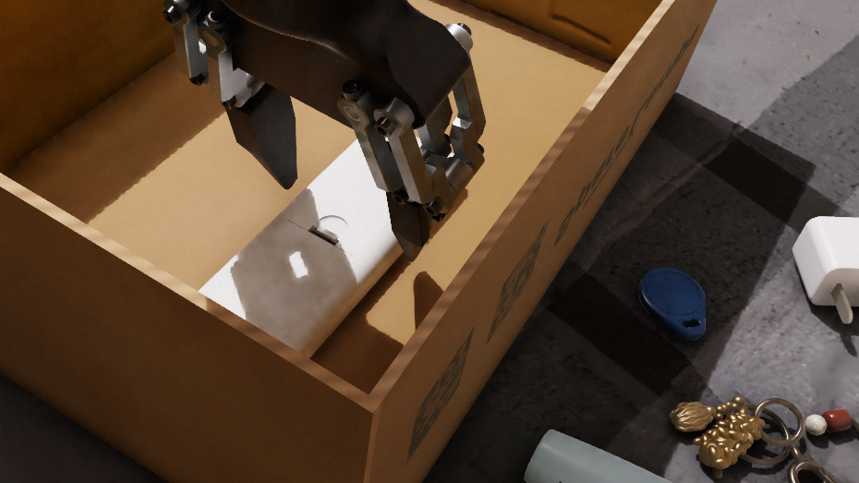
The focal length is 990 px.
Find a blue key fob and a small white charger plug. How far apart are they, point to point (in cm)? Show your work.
Blue key fob: at (661, 290), depth ~ 38.5 cm
Small white charger plug: at (852, 270), depth ~ 37.7 cm
Difference in the image plane ~ 7.1 cm
Depth difference = 38.5 - 37.7 = 0.8 cm
Total distance = sqrt(difference in the image plane**2 + depth difference**2) = sqrt(7.1**2 + 0.8**2) = 7.1 cm
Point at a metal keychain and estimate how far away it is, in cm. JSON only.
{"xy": [721, 436], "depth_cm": 33.8}
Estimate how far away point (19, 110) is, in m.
0.39
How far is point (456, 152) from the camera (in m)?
0.31
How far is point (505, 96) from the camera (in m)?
0.46
